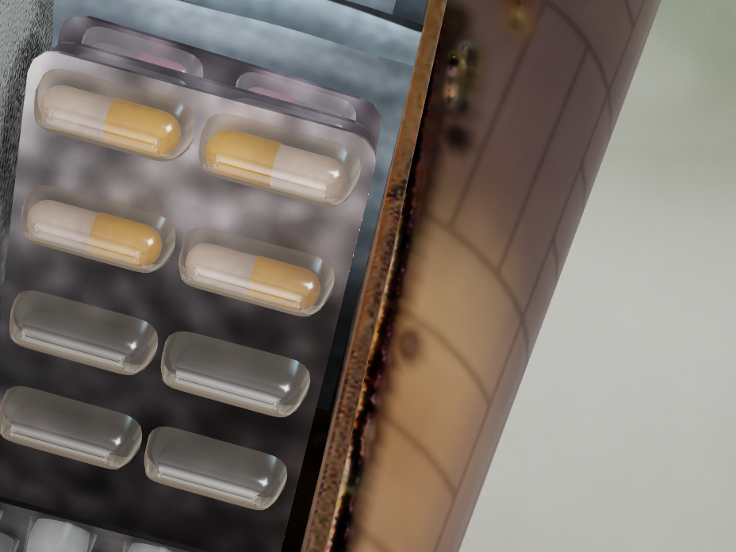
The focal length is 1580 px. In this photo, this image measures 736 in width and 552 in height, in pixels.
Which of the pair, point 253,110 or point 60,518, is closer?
point 60,518

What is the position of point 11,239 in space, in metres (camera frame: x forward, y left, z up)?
(0.253, 0.057, 0.006)

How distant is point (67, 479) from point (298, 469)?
42 millimetres

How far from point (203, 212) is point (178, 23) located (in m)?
0.031

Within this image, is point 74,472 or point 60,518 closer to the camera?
point 60,518

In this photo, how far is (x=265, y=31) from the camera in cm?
24.9

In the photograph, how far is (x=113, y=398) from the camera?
266mm

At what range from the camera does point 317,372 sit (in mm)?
257

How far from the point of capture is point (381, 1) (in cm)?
25.3

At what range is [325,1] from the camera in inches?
9.91

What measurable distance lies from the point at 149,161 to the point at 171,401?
0.146ft

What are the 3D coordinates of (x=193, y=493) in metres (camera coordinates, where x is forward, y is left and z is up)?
(0.273, 0.030, -0.038)

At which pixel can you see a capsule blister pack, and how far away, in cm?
[211,308], 25.3 cm

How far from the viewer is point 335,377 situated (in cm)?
30.1

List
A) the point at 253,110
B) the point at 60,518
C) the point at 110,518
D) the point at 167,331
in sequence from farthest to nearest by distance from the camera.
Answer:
the point at 110,518 > the point at 167,331 > the point at 253,110 > the point at 60,518

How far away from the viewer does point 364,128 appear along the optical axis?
245 mm

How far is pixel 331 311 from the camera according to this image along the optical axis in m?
0.250

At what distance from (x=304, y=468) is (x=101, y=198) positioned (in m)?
0.079
